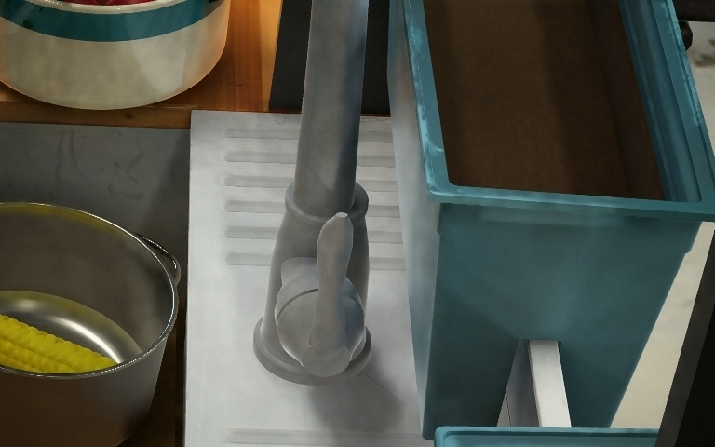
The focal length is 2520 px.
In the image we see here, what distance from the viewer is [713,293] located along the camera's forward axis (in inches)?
13.84

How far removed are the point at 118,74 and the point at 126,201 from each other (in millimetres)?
84

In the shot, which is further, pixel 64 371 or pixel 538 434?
pixel 64 371

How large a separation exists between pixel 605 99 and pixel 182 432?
0.287 metres

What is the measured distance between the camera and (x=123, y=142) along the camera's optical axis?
1.156m

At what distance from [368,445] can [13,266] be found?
0.253 metres

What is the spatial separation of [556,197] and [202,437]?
0.210 meters

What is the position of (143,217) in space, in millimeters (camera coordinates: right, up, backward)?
(-100, 3, -1182)

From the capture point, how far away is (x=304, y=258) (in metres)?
0.970

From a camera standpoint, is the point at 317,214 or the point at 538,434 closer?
the point at 538,434

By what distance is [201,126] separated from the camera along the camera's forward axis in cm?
113.4

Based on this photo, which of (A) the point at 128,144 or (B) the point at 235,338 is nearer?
(B) the point at 235,338

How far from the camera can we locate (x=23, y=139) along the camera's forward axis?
115.2cm

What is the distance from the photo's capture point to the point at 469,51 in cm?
97.0

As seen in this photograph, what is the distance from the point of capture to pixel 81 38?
109.9 cm

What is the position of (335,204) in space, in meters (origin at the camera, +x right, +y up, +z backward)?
(-0.008, 0.007, -0.959)

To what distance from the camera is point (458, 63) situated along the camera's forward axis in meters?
0.962

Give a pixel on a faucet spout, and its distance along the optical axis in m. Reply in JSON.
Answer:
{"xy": [330, 115], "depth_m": 0.935}
